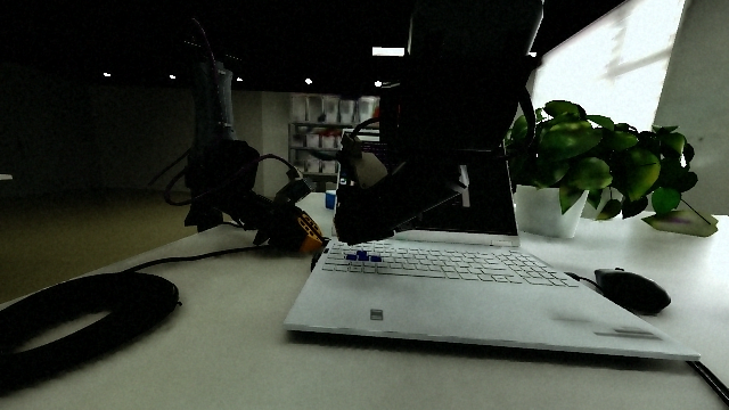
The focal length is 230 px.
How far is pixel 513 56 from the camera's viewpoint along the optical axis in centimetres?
11.5

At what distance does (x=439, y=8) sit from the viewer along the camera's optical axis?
0.107 meters

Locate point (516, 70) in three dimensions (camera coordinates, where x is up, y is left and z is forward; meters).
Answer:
(0.070, -0.079, 0.117)

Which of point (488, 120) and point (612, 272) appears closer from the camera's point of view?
point (488, 120)

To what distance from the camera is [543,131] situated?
557mm

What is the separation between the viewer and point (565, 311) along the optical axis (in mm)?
238

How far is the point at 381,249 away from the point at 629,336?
27.6 cm

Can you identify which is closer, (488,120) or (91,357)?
(488,120)

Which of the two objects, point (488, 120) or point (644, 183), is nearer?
point (488, 120)

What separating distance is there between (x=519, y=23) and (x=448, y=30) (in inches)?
1.27

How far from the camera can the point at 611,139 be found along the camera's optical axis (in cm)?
47.5

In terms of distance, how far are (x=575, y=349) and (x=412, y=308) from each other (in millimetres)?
137

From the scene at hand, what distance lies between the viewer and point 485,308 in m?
0.237

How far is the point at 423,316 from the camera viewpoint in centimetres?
22.0

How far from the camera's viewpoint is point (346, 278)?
0.282 meters

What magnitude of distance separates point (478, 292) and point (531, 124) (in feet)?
0.611

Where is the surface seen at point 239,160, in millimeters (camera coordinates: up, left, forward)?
(68, 187, 340)
